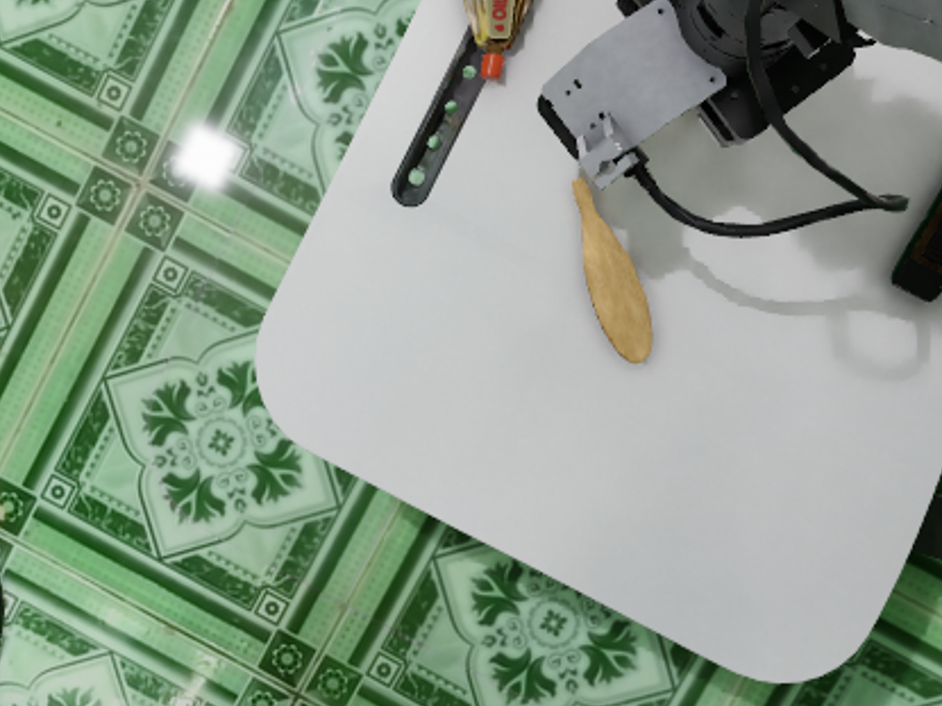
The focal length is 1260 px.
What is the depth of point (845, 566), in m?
0.72
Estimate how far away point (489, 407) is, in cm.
72.7
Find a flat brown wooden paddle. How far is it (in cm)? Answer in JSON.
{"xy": [625, 318], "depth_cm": 70.6}
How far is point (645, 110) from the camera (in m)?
0.59
